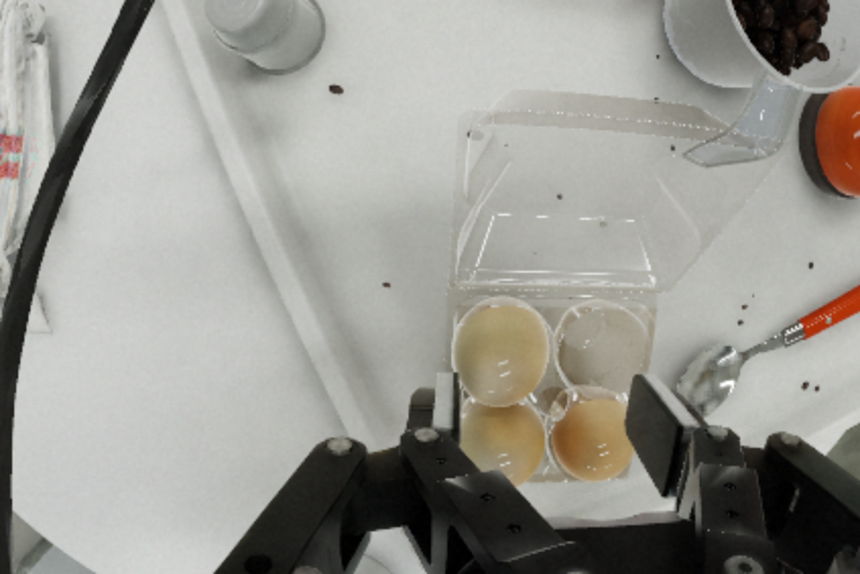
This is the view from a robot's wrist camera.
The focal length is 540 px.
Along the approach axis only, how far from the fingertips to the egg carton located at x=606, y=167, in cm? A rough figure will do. 6
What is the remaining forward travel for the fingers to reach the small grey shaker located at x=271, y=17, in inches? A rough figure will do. 2
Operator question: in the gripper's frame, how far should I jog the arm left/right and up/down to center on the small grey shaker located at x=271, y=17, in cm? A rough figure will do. left by 10, up by 13
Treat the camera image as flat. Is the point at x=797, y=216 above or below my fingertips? above
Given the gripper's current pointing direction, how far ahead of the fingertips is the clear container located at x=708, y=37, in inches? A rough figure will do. 3
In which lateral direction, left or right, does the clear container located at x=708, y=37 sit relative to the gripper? right
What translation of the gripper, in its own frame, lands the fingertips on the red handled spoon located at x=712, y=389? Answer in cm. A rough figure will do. right by 13, down by 6, forward by 12
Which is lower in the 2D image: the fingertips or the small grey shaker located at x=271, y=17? the fingertips
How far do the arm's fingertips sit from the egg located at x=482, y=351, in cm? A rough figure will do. 6
